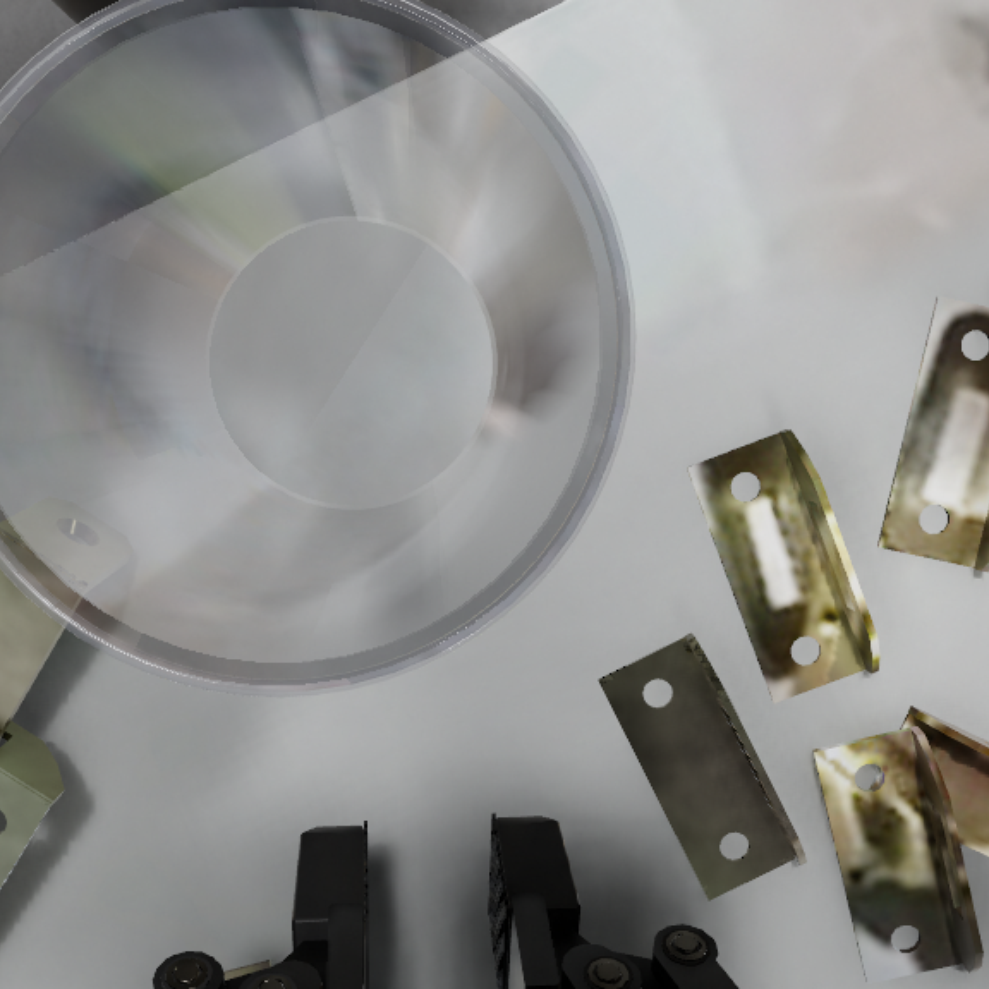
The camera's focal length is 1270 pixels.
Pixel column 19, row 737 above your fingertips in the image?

Yes

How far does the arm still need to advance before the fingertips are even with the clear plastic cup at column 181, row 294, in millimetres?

Approx. 43 mm

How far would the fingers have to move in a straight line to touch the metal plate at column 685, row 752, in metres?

Approx. 0.050 m

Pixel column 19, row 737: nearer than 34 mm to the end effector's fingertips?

No

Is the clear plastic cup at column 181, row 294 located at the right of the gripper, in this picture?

No

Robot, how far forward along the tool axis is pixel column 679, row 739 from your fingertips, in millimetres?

Approx. 27 mm

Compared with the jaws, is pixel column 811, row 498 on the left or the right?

Right

